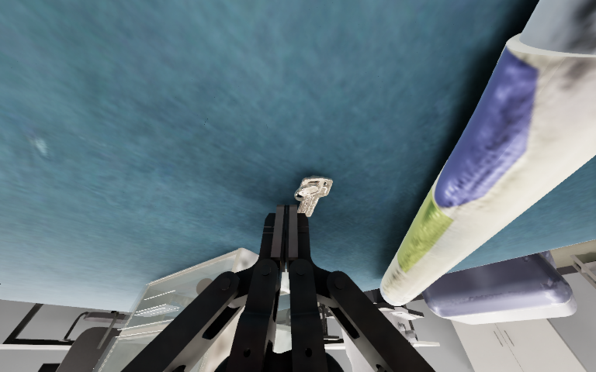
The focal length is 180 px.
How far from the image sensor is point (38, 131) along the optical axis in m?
0.094

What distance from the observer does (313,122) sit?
91mm

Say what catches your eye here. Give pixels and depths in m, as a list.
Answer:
- silver keys (308, 204): 0.134 m
- long white cylinder (505, 158): 0.069 m

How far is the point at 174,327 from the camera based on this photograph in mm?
75

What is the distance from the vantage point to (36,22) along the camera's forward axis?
0.064 metres

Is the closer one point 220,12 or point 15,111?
point 220,12

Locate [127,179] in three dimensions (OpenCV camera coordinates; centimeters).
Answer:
(-11.2, -0.4, 12.0)

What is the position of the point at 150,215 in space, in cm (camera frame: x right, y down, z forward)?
(-12.2, 2.5, 15.1)

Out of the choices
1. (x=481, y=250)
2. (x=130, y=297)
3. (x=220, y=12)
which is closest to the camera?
(x=220, y=12)

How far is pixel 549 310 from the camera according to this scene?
0.304m

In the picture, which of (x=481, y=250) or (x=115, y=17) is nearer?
(x=115, y=17)

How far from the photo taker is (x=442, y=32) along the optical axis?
0.217 feet

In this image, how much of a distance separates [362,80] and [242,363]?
0.384ft

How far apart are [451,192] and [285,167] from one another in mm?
90

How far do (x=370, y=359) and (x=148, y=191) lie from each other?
0.162 m

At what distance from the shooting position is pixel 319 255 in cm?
21.1

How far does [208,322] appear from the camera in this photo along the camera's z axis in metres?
0.076

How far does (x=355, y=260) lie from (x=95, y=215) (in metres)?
0.256
